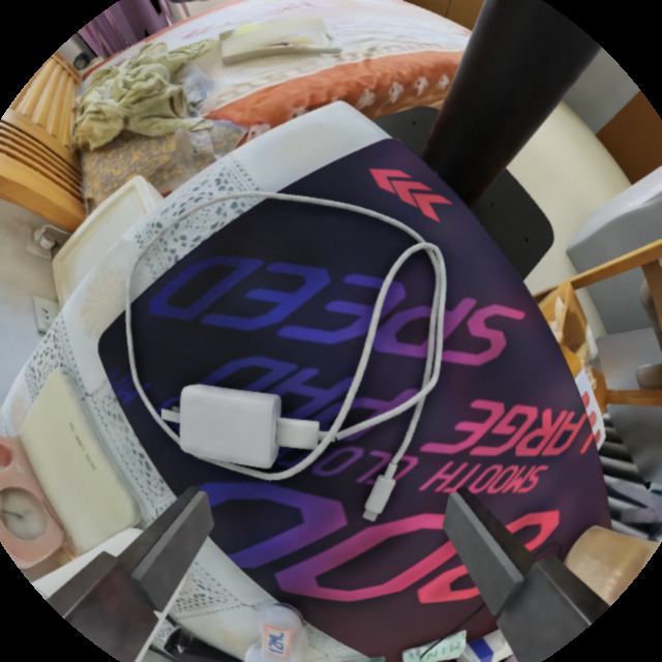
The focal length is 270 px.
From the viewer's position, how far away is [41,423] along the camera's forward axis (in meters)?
0.139

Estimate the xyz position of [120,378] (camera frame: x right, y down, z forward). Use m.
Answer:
(-0.154, 0.035, 0.155)

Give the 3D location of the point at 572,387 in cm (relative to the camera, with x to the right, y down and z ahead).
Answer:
(20.0, 4.7, 15.7)

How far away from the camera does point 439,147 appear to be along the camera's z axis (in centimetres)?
37.5

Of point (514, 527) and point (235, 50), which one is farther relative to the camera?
point (235, 50)

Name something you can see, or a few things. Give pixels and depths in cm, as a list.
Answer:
- white charging cable [371,332]: 14.3 cm
- green crumpled blanket [158,110]: 39.8 cm
- white charger plug [226,429]: 12.6 cm
- white bottle [290,631]: 10.4 cm

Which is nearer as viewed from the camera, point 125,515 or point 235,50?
point 125,515

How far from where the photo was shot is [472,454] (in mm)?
151

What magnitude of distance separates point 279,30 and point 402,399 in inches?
51.16

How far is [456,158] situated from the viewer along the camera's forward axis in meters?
0.362

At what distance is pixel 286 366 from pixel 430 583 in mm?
208

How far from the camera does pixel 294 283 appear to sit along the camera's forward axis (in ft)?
0.539

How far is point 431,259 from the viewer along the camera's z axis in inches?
6.44

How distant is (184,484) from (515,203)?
85.6 centimetres

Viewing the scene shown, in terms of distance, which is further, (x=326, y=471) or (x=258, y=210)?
(x=258, y=210)

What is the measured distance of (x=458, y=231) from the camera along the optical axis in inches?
6.74

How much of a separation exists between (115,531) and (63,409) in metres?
0.113

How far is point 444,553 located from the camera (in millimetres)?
141
